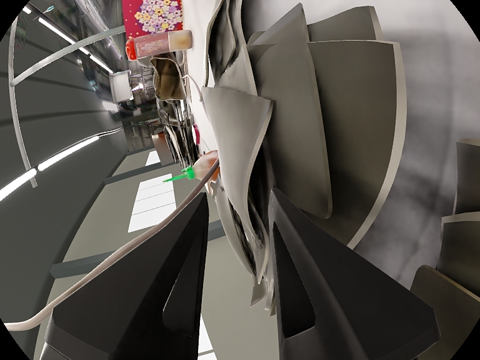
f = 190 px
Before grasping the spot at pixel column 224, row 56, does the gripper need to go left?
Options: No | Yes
Yes
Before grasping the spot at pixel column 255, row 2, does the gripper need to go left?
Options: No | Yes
No
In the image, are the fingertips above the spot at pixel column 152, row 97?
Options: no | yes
no
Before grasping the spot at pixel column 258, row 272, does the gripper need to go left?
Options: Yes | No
No
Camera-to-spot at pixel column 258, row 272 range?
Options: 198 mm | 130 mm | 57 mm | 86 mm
198 mm
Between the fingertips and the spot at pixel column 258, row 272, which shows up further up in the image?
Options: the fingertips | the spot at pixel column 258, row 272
the fingertips
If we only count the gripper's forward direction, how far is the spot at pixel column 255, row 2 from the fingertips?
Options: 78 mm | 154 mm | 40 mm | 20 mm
154 mm
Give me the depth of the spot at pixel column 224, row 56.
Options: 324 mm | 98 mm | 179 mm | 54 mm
179 mm
